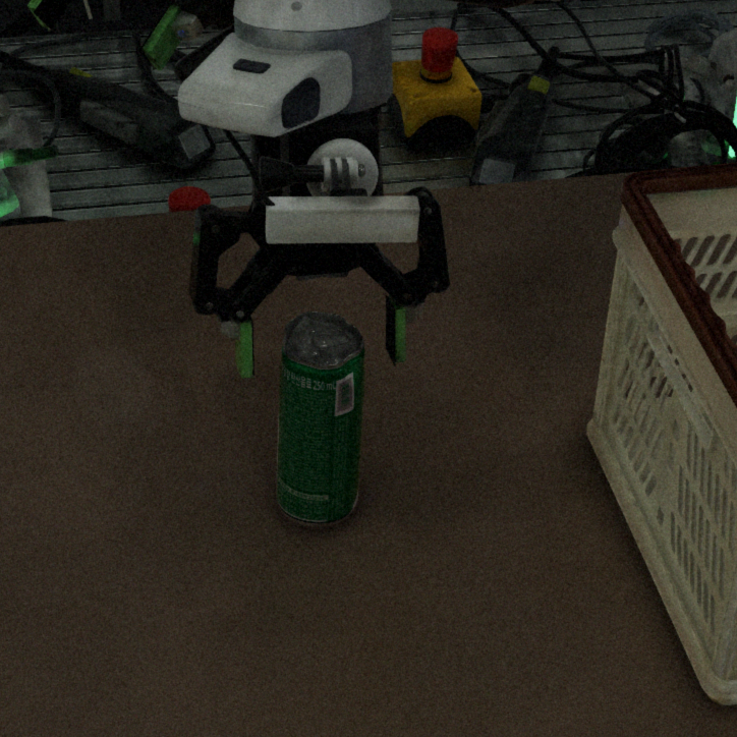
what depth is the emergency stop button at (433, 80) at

Approx. 5.6 feet.

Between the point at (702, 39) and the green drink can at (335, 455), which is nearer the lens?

The green drink can at (335, 455).

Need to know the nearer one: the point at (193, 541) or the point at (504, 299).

The point at (193, 541).

